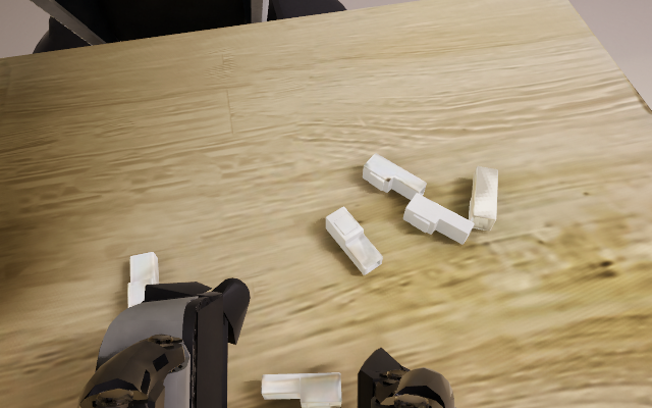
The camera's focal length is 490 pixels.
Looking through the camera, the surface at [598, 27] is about 138.5 cm away.
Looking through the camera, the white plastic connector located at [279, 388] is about 15.8 cm away.
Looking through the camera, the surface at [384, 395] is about 9.7 cm away.
